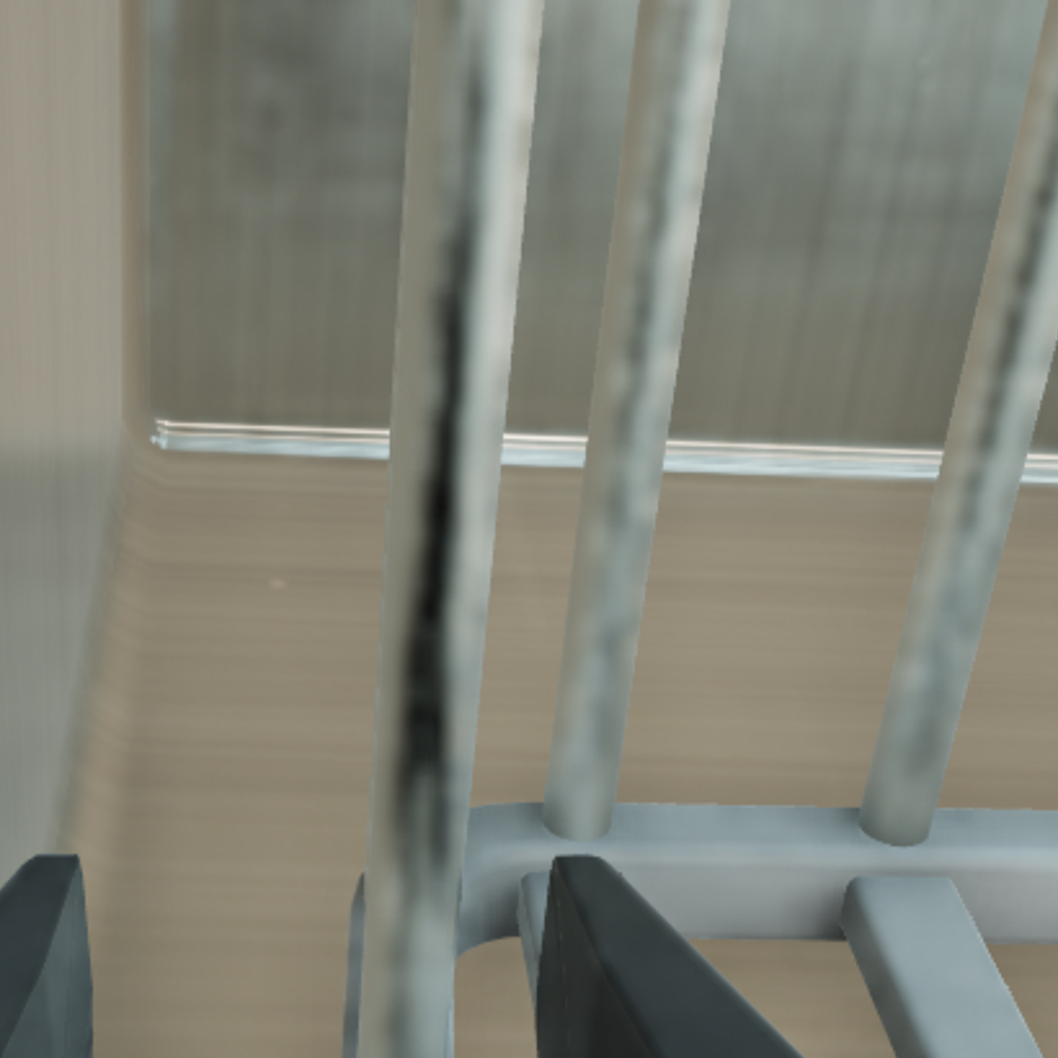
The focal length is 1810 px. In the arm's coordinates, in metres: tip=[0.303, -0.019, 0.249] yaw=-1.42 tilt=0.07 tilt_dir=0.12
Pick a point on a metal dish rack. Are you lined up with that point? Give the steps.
Metal dish rack: at (968, 876)
Where the gripper would land: (294, 131)
Error right in the image ≈ 0.060 m
Error up in the image ≈ -0.026 m
Image right, in the arm's axes = (cos(yaw), sin(yaw)) = (cos(-1.42), sin(-1.42)) = (0.150, -0.989)
Image up, in the arm's axes = (-sin(yaw), cos(yaw)) = (0.989, 0.150)
Move = error right * image right + error up * image up = 0.060 * (0.150, -0.989) + (-0.026) * (0.989, 0.150) = (-0.017, -0.063) m
Target = tip + move = (0.303, -0.019) + (-0.017, -0.063) = (0.286, -0.082) m
Length of the move = sqrt((-0.017)^2 + (-0.063)^2) = 0.065 m
Lined up (within 0.02 m)? 0.065 >= 0.02, so no
